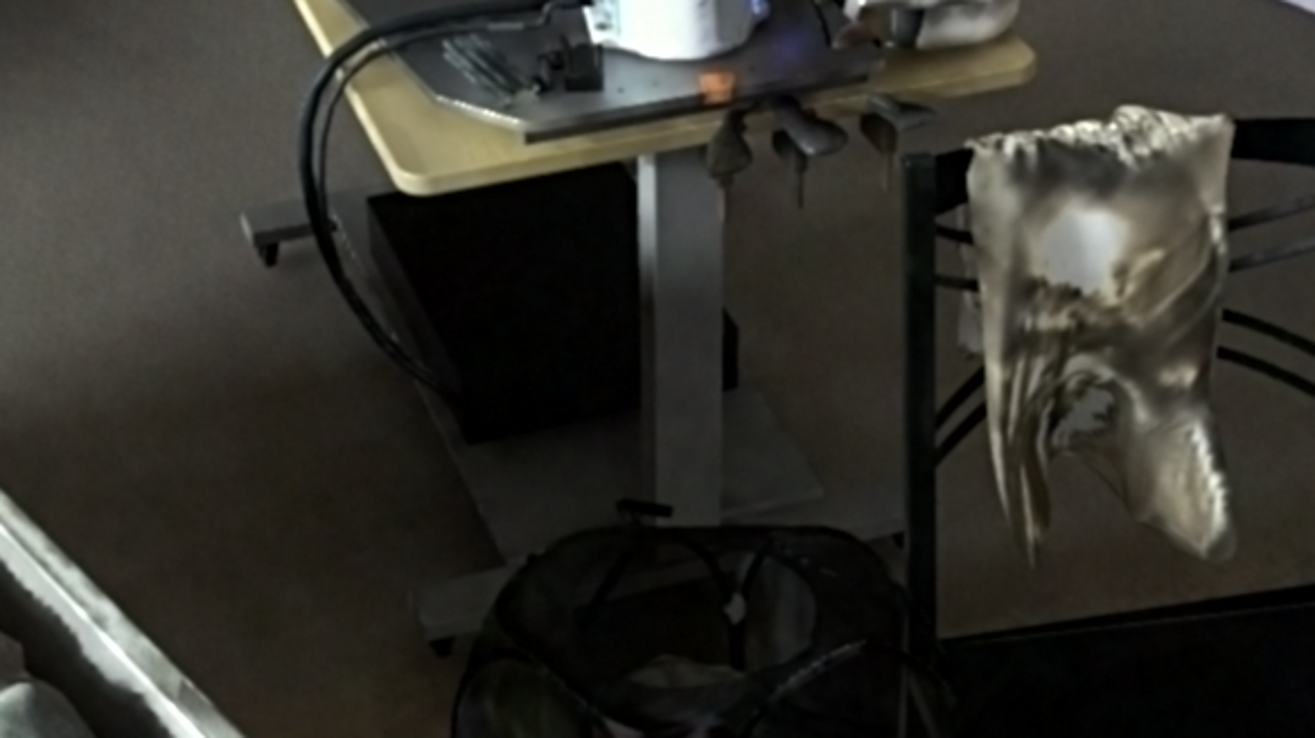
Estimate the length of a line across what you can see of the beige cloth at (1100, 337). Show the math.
Physical size: about 22.8 cm
Opposite edges: (958, 337), (1218, 337)
Size in the image = 1218 - 958 = 260 px
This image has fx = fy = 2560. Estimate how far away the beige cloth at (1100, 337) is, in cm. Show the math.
Distance = focal length * physical size / size in the image = 2560 * 22.8 / 260 = 224.5 cm
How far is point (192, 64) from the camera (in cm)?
423.9
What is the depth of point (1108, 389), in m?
2.316
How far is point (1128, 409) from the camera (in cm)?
229.8
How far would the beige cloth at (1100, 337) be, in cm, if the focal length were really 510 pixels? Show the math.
Distance = focal length * physical size / size in the image = 510 * 22.8 / 260 = 44.7 cm
